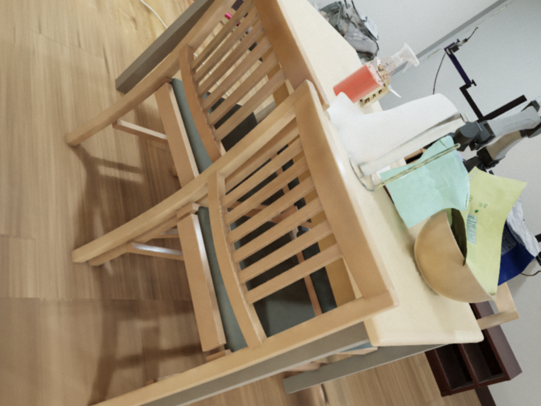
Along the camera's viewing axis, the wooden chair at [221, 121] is 1.41 metres out.
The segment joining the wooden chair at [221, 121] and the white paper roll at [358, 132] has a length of 0.46 metres.
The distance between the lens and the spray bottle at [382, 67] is 1.28 metres.
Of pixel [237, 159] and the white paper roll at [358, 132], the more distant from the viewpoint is the white paper roll at [358, 132].
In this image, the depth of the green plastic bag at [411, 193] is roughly 1.22 metres.
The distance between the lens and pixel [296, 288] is 1.30 metres.
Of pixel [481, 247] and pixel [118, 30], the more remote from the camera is pixel [118, 30].
